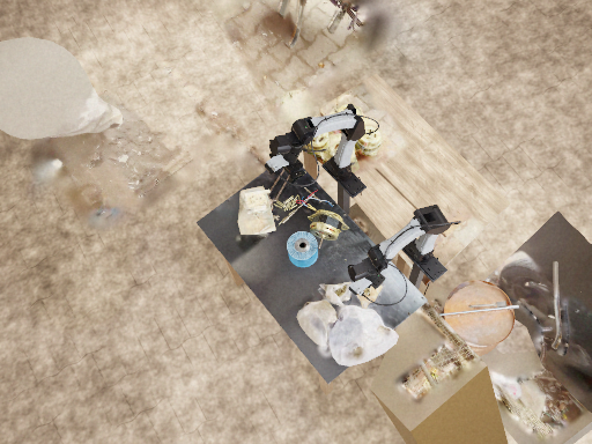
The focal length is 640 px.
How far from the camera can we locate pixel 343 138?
252.9 cm

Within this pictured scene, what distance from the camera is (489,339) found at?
2.833 metres

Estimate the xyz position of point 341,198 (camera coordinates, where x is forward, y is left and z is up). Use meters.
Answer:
(2.985, -0.212, 0.110)

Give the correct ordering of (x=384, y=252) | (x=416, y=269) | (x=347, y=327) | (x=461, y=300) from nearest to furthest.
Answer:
(x=384, y=252) < (x=347, y=327) < (x=416, y=269) < (x=461, y=300)

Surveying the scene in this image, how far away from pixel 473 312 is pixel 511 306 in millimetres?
168

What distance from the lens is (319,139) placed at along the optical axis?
121.48 inches

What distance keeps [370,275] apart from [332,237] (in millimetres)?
281

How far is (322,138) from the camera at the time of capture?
10.134ft

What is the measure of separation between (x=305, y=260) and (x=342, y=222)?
0.723 feet

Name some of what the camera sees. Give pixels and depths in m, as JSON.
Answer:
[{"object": "blue spool", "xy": [308, 248], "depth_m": 2.605}]

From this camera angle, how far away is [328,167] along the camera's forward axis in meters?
2.835

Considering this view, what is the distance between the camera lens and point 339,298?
8.373 feet

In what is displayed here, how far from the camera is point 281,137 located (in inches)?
91.38

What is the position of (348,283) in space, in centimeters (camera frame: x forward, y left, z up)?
(258.6, -21.2, -24.9)

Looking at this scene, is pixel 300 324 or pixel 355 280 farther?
pixel 300 324

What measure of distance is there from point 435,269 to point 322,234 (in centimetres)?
48.3

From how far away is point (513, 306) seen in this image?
286.6 cm

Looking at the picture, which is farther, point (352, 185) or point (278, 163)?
point (352, 185)
